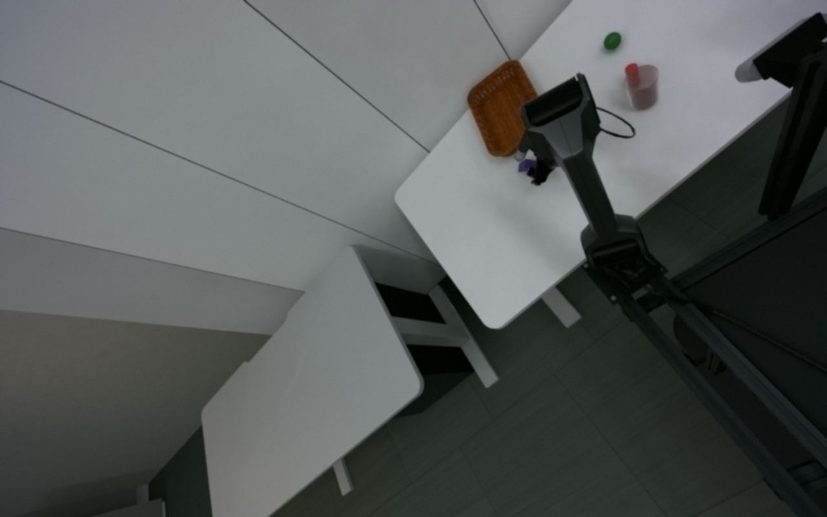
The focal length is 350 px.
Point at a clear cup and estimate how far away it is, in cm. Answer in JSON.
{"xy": [645, 87], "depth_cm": 87.1}
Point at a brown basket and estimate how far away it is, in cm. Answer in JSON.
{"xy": [506, 139], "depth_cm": 108.6}
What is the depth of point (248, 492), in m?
1.480
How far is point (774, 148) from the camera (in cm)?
125.4
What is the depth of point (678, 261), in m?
1.350
